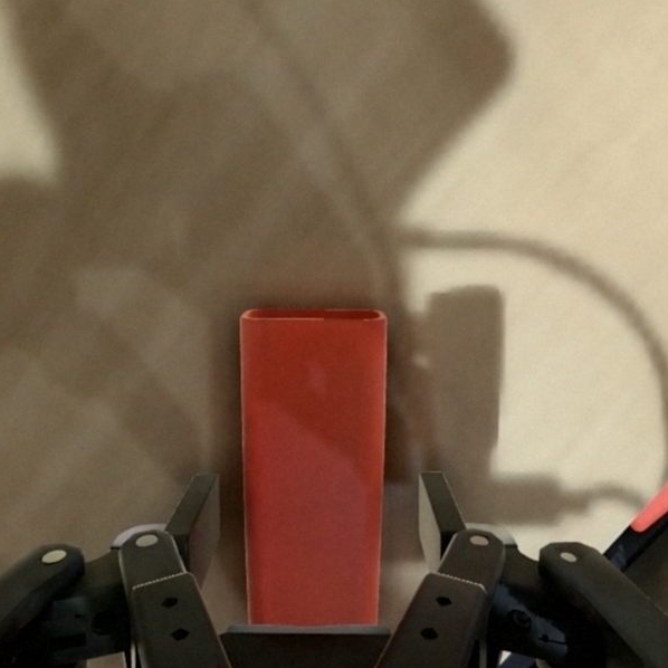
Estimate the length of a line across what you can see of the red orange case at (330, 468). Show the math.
Real size ≈ 4.1 cm
Edge pixels: (243, 468), (383, 468)
Size in pixels = 383 - 243 = 140 px
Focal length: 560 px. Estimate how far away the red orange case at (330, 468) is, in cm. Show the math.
Distance from the camera = focal length * real size / size in pixels = 560 * 4.1 / 140 = 16.4 cm
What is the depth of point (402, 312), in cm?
17.9
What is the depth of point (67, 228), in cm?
17.6
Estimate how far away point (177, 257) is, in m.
0.177
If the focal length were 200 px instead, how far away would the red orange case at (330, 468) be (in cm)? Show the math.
Distance from the camera = focal length * real size / size in pixels = 200 * 4.1 / 140 = 5.9 cm
